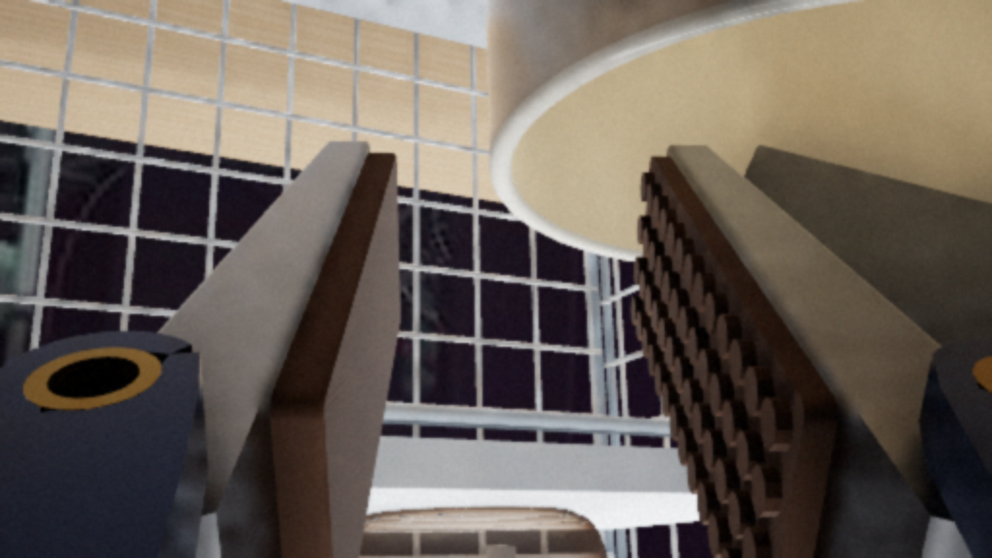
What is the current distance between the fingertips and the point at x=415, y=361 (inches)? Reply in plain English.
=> The point at x=415, y=361 lies roughly 9.5 inches from the fingertips.
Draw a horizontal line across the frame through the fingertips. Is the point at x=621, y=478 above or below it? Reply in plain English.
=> The point at x=621, y=478 appears below the fingertips in the frame.
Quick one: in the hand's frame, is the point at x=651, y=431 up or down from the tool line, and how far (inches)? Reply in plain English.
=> In the tool frame, the vertical correction needed to align with the point at x=651, y=431 is 2.8 inches down.
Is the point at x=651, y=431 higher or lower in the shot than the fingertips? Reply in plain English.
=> In the shot, the point at x=651, y=431 appears lower than the fingertips.
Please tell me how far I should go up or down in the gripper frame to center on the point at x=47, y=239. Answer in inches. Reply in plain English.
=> In the gripper's own frame, the vertical correction needed to align with the point at x=47, y=239 is 2.6 inches down.
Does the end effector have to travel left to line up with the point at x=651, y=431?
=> nope
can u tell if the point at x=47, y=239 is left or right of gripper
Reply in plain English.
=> With respect to the fingers, the point at x=47, y=239 is located on the left.
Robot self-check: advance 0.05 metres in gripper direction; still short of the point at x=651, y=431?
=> yep
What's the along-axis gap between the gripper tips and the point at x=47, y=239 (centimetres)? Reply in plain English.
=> Measured along the approach axis, the fingertips are short of the point at x=47, y=239 by 18.4 centimetres.
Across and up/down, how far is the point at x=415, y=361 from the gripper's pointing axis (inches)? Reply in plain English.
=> The alignment correction needed for the point at x=415, y=361 in the gripper's frame is 1.1 inches left and 4.8 inches down.
